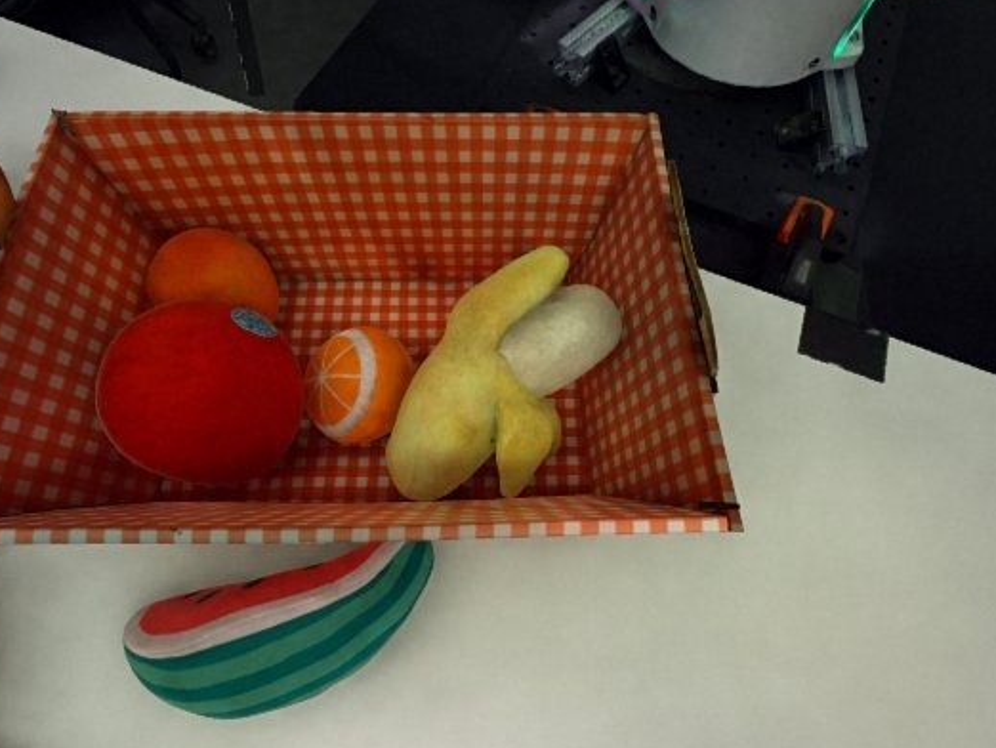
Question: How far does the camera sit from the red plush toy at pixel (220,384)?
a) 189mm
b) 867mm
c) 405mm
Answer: a) 189mm

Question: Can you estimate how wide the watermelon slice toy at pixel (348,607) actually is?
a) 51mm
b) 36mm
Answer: a) 51mm

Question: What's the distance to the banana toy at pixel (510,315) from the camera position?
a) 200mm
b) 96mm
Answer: a) 200mm

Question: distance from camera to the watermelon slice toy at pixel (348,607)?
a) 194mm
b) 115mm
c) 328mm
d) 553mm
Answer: a) 194mm

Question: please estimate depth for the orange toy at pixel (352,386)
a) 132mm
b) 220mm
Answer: b) 220mm

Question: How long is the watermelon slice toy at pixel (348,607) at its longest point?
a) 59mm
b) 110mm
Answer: b) 110mm

